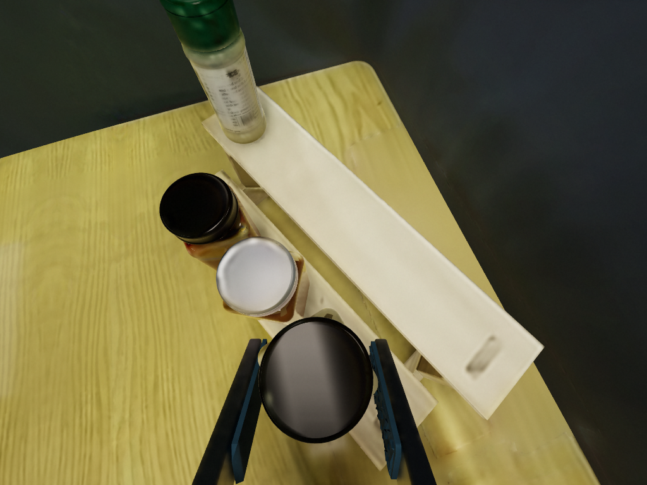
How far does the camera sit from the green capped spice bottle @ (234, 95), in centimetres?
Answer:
About 17.7 centimetres.
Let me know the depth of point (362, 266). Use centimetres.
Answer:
About 18.9 centimetres.
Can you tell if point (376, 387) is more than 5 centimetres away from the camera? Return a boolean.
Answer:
True
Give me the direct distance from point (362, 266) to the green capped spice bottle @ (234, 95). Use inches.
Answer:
About 5.5 inches.
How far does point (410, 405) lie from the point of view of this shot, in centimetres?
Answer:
About 21.8 centimetres.
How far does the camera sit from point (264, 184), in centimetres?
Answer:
About 21.0 centimetres.
